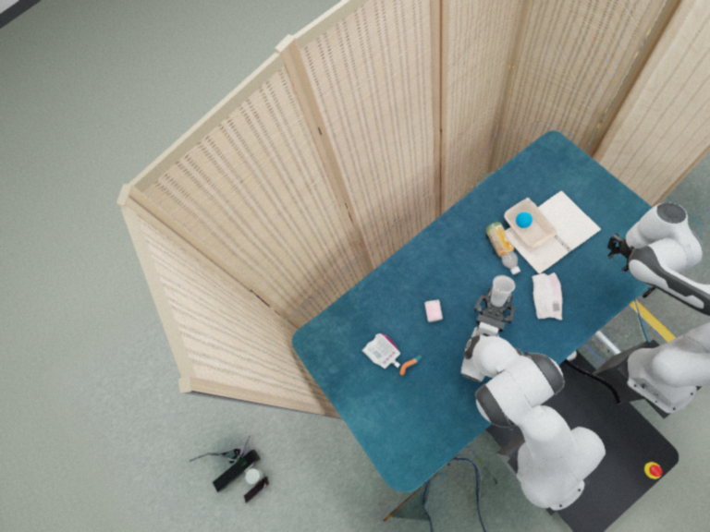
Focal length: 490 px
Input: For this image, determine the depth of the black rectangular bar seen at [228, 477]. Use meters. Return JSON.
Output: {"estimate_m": 2.44}
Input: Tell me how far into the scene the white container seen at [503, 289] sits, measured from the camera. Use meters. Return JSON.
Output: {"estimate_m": 1.80}
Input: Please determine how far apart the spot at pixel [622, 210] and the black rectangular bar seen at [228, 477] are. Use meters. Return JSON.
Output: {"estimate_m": 2.14}
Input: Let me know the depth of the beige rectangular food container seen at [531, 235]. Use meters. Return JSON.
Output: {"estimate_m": 1.92}
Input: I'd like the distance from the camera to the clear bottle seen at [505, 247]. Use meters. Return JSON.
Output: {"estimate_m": 1.87}
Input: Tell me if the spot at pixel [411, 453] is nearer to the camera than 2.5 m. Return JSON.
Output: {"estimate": true}
